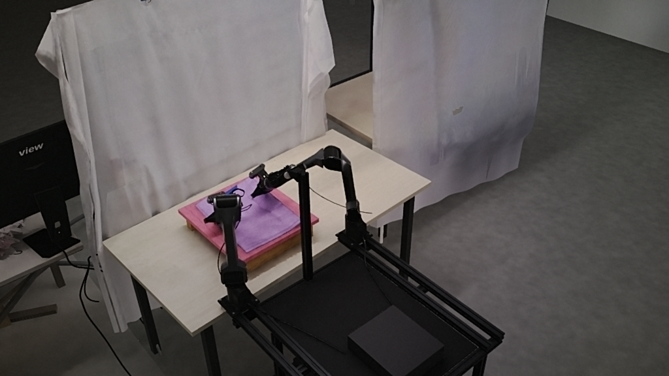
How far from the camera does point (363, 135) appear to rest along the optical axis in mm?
3494

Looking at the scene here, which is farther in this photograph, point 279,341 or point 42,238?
point 42,238

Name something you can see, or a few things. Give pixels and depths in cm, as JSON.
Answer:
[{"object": "box", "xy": [411, 347], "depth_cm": 217.4}]

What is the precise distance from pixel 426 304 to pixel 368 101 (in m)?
1.690

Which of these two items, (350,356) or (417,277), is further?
(417,277)

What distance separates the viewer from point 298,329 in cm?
233.0

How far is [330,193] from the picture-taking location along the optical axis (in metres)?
3.032

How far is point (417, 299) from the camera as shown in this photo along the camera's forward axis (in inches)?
96.69

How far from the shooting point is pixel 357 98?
3.832 m

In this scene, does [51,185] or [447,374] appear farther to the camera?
[51,185]

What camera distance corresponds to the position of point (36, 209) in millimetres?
2638

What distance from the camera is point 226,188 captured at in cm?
290.2

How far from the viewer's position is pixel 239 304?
92.51 inches

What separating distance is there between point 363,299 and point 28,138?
1471mm

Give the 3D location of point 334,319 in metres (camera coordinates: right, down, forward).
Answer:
(0.001, 0.500, 2.375)

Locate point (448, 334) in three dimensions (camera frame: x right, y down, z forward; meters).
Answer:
(0.421, 0.542, 2.310)

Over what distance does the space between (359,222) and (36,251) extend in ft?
4.580

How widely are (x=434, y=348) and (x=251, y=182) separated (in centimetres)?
117.5
